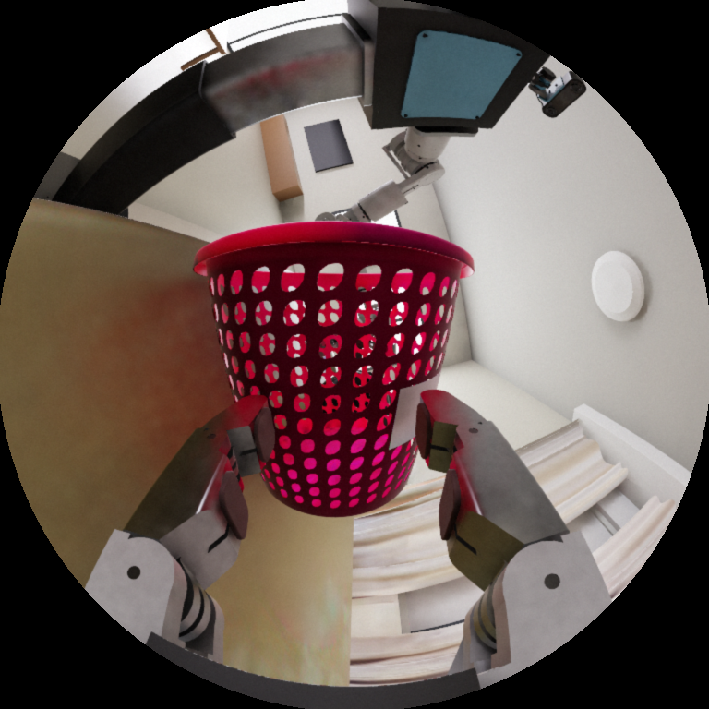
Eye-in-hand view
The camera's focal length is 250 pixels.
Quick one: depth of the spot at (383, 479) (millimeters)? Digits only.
203

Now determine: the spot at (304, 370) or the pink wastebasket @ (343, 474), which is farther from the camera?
spot at (304, 370)

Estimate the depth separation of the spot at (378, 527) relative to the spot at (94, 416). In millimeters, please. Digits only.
1262

